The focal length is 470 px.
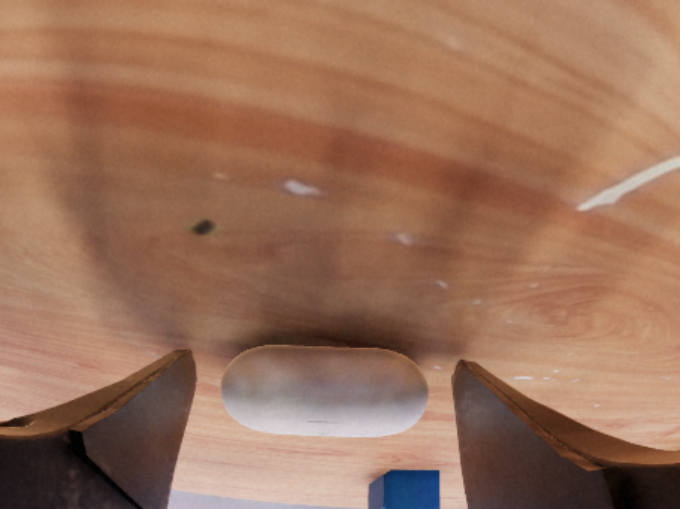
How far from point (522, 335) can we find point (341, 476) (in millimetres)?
270

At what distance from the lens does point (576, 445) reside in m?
0.075

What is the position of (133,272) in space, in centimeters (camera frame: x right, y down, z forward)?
(-5.4, 0.4, 11.5)

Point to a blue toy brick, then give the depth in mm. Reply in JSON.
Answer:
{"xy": [386, 500], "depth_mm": 307}

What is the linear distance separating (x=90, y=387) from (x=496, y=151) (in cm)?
20.4

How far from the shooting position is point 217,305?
0.128 m

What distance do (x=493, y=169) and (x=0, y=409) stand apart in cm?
34.6

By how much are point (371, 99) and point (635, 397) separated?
20.9cm

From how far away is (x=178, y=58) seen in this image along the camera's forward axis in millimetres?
66

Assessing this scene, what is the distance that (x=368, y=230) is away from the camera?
10.0cm

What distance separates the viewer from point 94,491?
3.08 inches

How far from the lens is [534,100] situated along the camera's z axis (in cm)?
7.1

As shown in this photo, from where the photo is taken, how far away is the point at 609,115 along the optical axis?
7.2 centimetres

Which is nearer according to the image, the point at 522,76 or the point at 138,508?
the point at 522,76

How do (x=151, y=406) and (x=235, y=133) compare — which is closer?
(x=235, y=133)

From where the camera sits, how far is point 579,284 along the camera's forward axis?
0.115 meters

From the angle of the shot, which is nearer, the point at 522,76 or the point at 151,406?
the point at 522,76

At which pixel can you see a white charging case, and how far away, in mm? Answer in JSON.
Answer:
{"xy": [377, 375], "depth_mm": 133}

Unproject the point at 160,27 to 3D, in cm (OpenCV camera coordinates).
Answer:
(-2.6, -3.5, 6.1)
